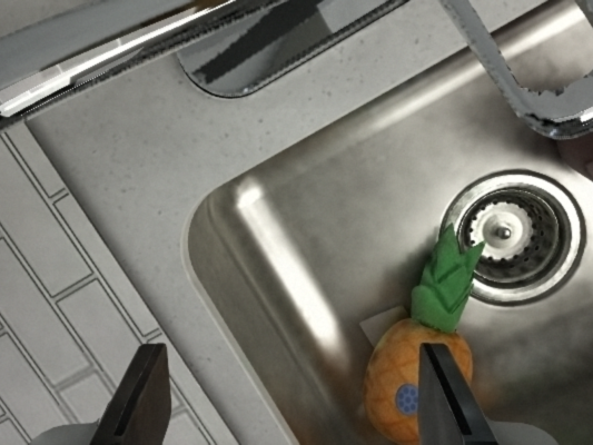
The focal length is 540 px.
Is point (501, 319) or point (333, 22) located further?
point (501, 319)

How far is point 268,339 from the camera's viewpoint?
0.407 metres

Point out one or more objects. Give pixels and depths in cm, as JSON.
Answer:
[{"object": "faucet", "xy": [567, 120], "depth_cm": 14.6}]

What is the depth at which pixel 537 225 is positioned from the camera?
1.544 feet

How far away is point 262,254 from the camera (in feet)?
1.515

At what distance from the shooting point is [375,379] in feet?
1.388

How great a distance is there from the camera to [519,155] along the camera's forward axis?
43.3cm

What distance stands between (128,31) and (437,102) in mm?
303

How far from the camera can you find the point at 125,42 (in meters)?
0.178

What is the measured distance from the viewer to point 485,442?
0.320ft

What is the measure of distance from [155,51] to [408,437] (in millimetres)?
343

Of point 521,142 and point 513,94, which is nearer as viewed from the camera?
point 513,94

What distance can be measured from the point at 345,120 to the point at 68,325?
0.824ft

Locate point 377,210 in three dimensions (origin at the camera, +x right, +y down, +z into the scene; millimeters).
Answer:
(68, -10, 455)

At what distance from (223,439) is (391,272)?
0.202m

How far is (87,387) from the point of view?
34.3 centimetres

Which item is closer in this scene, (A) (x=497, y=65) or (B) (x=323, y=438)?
(A) (x=497, y=65)

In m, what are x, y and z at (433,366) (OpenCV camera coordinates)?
(0.030, 0.032, 0.120)
